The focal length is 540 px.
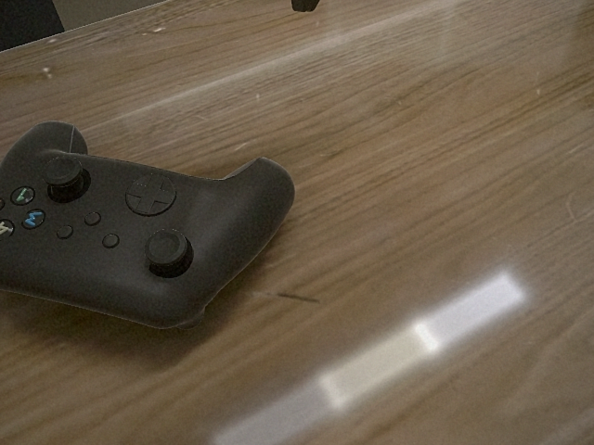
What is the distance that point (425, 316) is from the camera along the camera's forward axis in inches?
10.35

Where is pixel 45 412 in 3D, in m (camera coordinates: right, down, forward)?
(-0.112, 0.084, 0.238)

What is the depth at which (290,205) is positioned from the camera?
0.918ft

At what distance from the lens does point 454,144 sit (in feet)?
1.079

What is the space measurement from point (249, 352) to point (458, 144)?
18.0cm

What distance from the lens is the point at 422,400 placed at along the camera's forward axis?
0.240 metres

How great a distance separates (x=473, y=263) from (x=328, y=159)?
10.4 cm

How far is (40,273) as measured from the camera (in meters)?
0.231

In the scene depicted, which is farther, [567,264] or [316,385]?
[567,264]

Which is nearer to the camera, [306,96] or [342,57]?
[306,96]

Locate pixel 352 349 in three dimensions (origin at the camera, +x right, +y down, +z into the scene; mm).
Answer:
(26, 60, 253)

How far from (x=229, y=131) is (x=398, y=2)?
18.3 centimetres

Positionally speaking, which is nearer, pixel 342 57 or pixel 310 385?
pixel 310 385

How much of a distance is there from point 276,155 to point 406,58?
127mm

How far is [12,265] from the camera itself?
0.234 m

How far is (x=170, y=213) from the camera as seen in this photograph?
246 millimetres

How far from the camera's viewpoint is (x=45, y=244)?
9.35 inches
